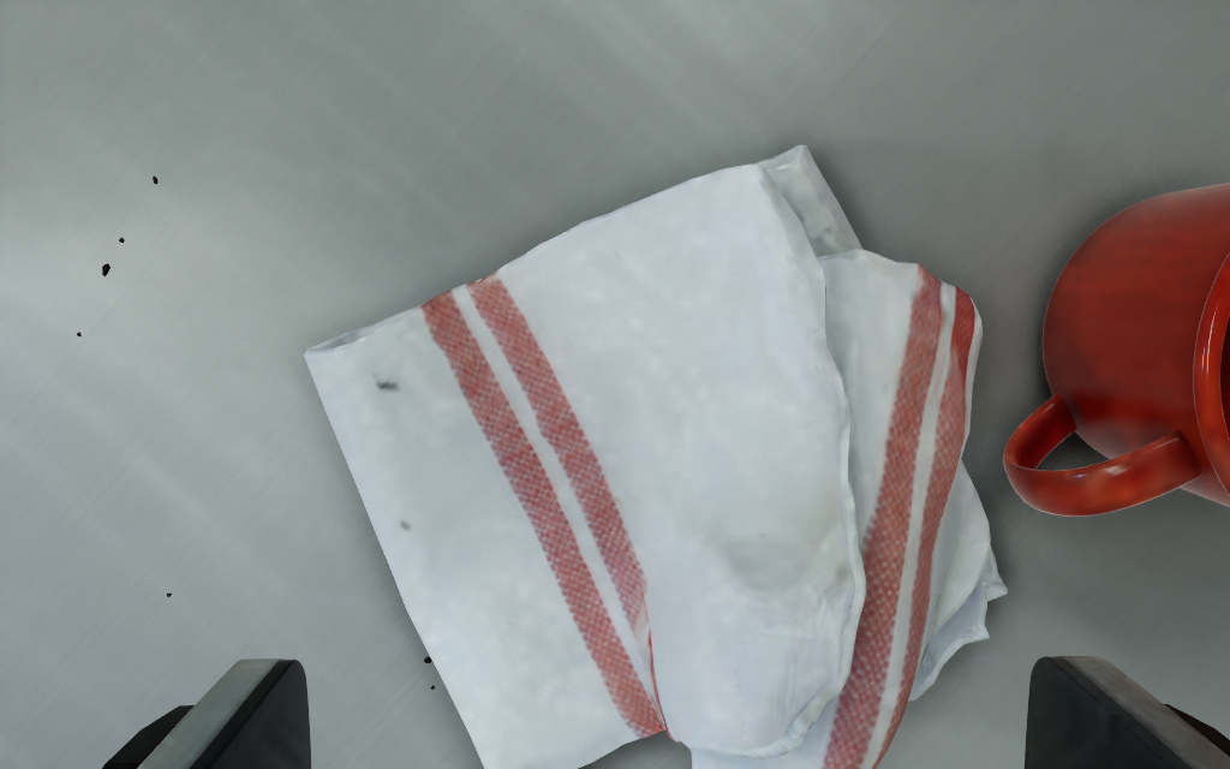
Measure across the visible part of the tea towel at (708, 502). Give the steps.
Real size ≈ 16.1 cm
Endpoints: (413, 623), (971, 396)
Size in pixels = √((971 − 413)² + (623 − 396)²) = 602 px
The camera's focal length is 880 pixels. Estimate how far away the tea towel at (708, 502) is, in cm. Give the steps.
Distance = focal length × real size ÷ size in pixels = 880 × 16.1 ÷ 602 = 23.5 cm
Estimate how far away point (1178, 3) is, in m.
0.24
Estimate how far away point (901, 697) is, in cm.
21.1
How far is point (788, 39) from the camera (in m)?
0.24
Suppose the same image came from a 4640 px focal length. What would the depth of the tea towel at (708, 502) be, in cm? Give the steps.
Distance = focal length × real size ÷ size in pixels = 4640 × 16.1 ÷ 602 = 124.1 cm
